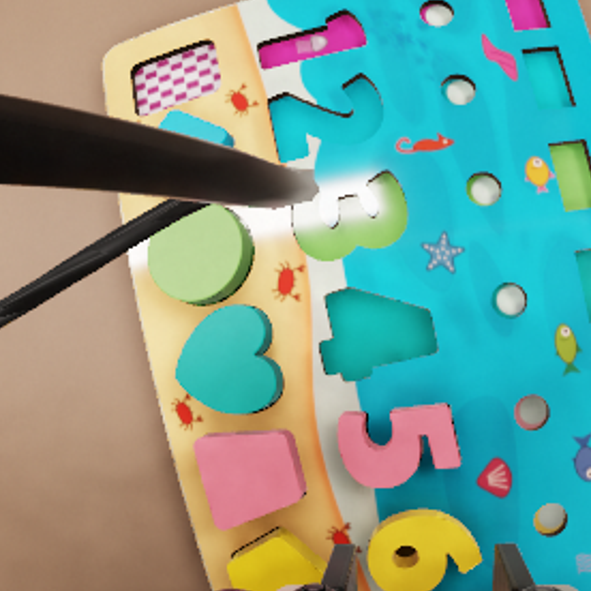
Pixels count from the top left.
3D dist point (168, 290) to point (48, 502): 10.2cm
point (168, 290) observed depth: 20.7cm
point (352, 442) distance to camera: 19.2cm
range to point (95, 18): 24.1cm
